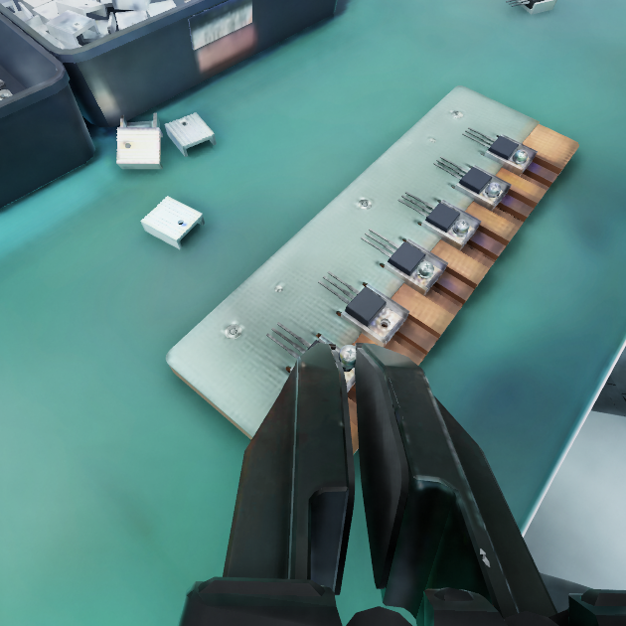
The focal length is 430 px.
the transistor located at [368, 313] depth value (centimetres): 13.6
the white heat sink located at [166, 224] depth value (centimetres): 15.8
the point at [359, 44] depth value (centimetres): 23.2
the point at [546, 391] depth value (centimetres): 13.7
the point at [68, 182] depth value (centimetres): 17.3
the point at [547, 541] depth value (centimetres): 77.8
estimated depth of the point at [63, 614] (centimetres): 10.4
depth to the point at [325, 328] (centimetres): 13.6
